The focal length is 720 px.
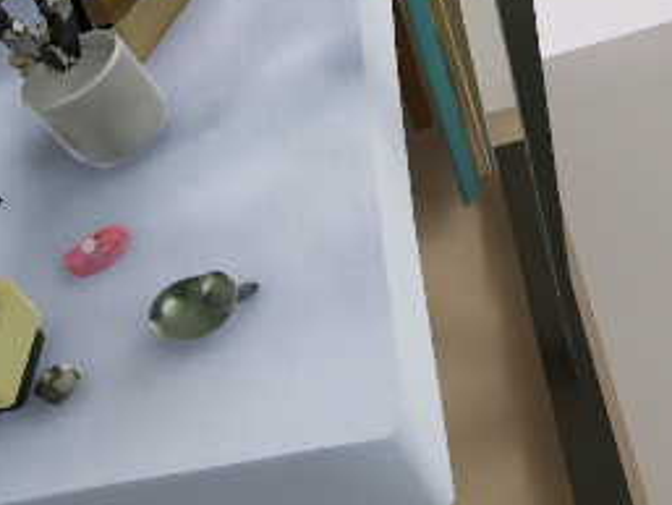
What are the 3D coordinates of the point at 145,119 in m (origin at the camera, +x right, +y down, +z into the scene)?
(-0.182, -0.124, 0.667)

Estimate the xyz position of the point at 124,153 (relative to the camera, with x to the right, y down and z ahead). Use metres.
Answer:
(-0.203, -0.093, 0.669)

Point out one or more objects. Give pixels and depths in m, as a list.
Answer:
- dark green ornament (220, 294): 0.486 m

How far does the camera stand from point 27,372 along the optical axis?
53.5cm

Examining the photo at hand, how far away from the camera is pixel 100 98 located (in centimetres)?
62.7

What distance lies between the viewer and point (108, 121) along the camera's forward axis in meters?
0.643

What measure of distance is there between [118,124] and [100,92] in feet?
0.115

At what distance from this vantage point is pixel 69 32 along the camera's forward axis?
0.616m

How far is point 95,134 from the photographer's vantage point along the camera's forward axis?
2.119 feet

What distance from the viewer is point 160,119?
0.685 m

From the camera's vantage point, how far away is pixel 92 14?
0.850 m

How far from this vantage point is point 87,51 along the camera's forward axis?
2.267ft
